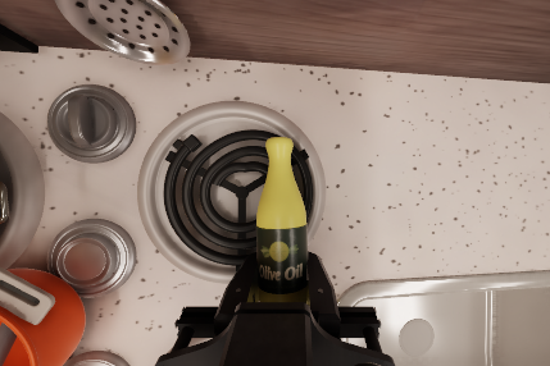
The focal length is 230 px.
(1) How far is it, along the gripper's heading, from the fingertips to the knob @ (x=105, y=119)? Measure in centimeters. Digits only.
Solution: 3.0
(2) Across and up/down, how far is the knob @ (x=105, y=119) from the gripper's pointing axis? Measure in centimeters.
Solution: left 12.2 / up 9.7
